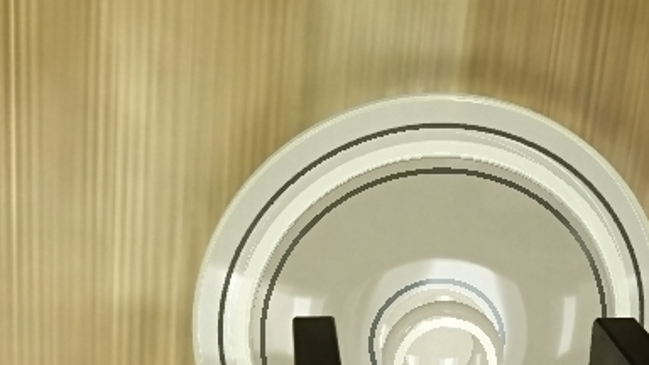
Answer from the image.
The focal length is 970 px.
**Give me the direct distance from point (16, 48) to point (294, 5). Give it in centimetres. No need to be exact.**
The distance is about 5 cm.

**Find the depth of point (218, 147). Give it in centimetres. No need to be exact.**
18 cm or so.

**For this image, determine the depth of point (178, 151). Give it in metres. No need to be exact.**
I'd say 0.18 m.

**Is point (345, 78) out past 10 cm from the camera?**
yes

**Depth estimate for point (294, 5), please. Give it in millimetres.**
It's roughly 178 mm from the lens.

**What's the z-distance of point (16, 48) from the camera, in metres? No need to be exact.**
It's 0.18 m away.

